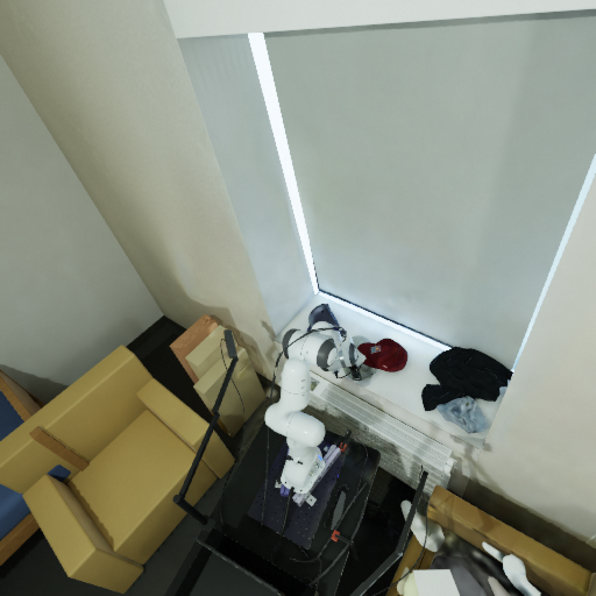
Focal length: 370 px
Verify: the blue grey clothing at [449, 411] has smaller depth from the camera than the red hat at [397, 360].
Yes.
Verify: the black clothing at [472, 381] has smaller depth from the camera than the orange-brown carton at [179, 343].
Yes.
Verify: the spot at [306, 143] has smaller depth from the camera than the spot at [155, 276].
Yes.
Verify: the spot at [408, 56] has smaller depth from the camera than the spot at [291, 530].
Yes.
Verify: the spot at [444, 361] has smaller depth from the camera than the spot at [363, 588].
No.
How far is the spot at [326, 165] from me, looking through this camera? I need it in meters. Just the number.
1.69
